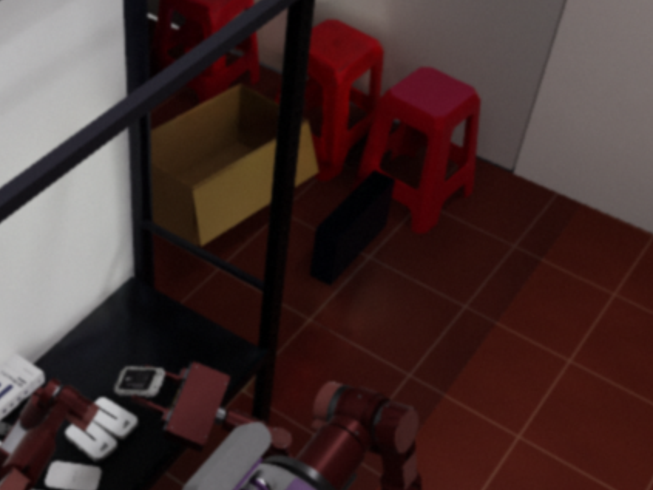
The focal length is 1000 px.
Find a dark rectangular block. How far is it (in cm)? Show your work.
Position in the image: (360, 209)
Opposite edges: (310, 271), (395, 180)
Size in pixels = √((395 − 310)² + (271 − 180)²) = 125 px
True size ≈ 46.4 cm
Depth = focal length × true size ÷ size in pixels = 1000 × 46.4 ÷ 125 = 371.2 cm
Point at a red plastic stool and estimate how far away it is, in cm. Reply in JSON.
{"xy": [431, 105], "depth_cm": 360.1}
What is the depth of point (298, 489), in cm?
155.7
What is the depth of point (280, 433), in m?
2.036
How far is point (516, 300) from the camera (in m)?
3.612
